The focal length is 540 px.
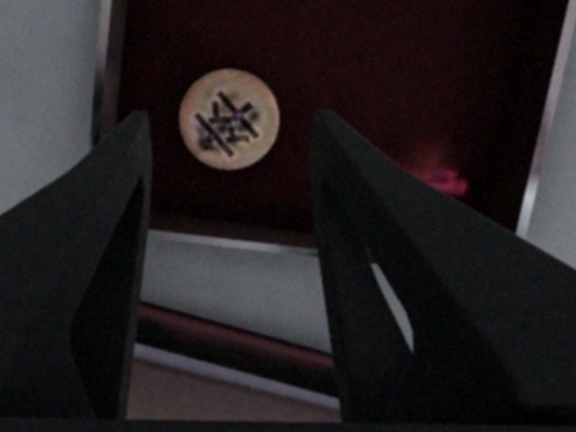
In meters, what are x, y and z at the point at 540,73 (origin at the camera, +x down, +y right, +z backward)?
(-0.036, 0.061, -0.141)

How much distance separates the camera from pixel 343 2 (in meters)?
0.143

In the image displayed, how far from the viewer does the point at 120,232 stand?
0.103 meters

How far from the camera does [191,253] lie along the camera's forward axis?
16.3 cm

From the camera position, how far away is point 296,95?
15.0cm

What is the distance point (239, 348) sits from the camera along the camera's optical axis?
16.1 centimetres

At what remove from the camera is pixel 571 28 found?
133mm

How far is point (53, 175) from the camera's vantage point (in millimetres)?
151

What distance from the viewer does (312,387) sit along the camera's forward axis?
15.7 cm

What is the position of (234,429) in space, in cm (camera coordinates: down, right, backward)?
(1.6, -0.4, -4.4)

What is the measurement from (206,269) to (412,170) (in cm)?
6.7

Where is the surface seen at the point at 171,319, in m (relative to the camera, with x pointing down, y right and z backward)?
(0.031, -0.036, -0.162)

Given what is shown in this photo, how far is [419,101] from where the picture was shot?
154 mm

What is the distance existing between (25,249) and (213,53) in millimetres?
98
